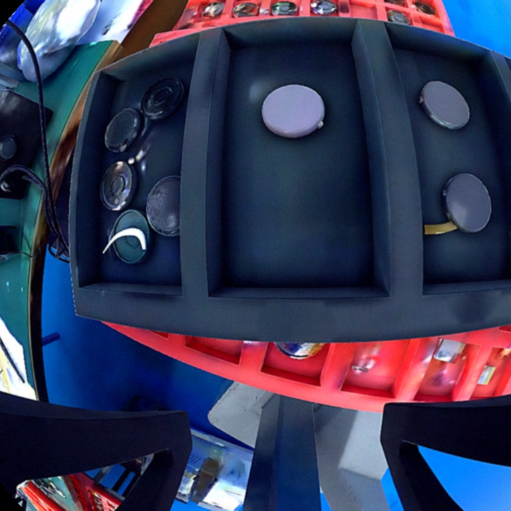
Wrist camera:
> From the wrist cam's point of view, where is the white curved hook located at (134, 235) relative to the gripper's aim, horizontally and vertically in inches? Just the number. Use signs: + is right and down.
[-5.1, -3.3]
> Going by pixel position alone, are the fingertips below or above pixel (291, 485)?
above
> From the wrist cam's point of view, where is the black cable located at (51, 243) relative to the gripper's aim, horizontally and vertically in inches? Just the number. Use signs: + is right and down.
[-12.0, -3.5]
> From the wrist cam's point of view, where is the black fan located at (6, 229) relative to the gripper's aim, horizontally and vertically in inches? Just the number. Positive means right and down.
[-14.3, -3.9]
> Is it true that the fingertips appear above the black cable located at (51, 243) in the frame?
no
